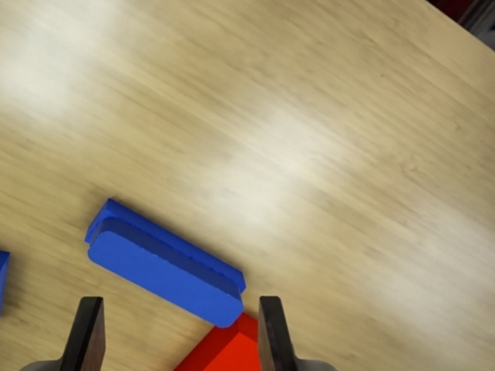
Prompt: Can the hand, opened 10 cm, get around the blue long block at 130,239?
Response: yes

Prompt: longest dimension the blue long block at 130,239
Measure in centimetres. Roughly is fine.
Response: 13

